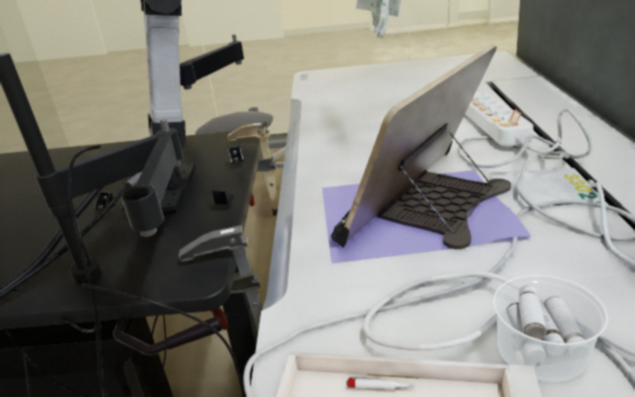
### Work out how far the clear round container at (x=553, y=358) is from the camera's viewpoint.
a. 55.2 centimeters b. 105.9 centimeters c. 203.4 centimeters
a

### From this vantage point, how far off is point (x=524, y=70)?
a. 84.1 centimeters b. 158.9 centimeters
b

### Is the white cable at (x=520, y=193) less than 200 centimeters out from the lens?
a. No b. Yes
b

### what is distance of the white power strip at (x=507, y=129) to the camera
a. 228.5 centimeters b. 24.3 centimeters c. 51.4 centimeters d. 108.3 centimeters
d

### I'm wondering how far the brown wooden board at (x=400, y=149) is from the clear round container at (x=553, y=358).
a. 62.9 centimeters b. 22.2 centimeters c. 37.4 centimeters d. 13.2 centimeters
c

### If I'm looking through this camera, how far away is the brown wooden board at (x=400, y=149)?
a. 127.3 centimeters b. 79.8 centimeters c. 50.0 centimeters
b

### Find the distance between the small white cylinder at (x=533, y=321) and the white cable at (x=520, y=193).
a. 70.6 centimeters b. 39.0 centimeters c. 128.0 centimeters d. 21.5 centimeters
b

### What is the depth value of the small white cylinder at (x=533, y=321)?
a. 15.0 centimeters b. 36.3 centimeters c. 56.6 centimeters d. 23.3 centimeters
c

